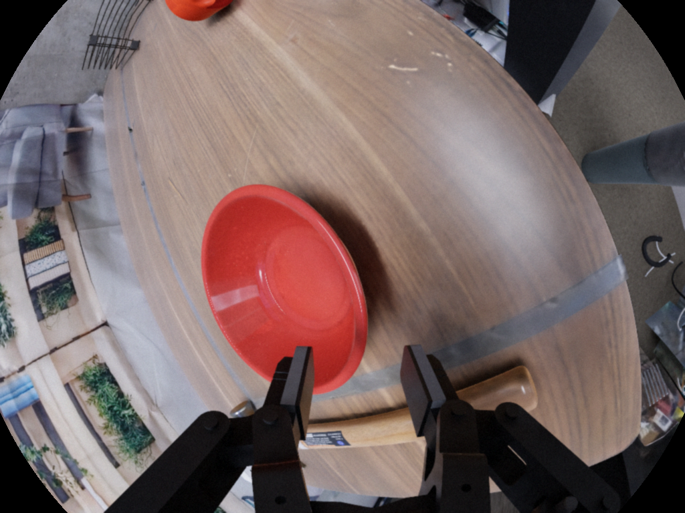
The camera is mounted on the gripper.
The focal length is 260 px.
### What is the distance between the camera and the black wire rack at (134, 48)? (in millimetres)
342 mm

### What's nearer the camera in this picture, the point at (254, 227) or the point at (206, 384)?
the point at (254, 227)

### Depth reading at the red bowl at (257, 232)? (in millimetres)
220 mm

### So how far is the point at (211, 316) from the black wire rack at (134, 48)? (in millimetres)
689 mm

### I'd like the distance from the camera to the point at (283, 4). (in millimetres)
166 mm

